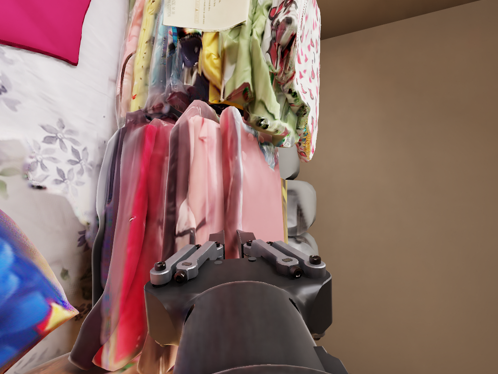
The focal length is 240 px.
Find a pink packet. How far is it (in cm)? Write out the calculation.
Pixel: (204, 199)
Endpoints: (188, 181), (223, 180)
Span in pixels = √((223 − 188)² + (181 − 180)²) = 35 px
Physical span ≈ 3.4 cm
Depth = focal length × physical span ÷ span in pixels = 240 × 3.4 ÷ 35 = 23.3 cm
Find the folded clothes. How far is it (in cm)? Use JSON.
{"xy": [180, 217], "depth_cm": 21.1}
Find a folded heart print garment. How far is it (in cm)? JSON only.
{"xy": [301, 71], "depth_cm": 40.3}
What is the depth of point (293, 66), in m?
0.280
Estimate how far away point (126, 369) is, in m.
0.241
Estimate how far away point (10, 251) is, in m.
0.139
